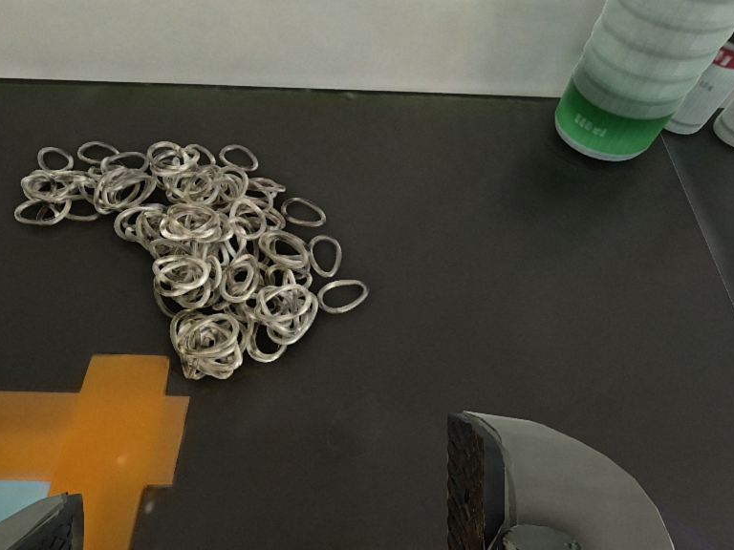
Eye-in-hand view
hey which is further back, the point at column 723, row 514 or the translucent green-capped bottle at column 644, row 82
The translucent green-capped bottle at column 644, row 82
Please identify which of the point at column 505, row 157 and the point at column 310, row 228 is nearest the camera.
The point at column 310, row 228
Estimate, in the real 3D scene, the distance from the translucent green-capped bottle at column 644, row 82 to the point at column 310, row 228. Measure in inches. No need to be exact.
About 8 inches
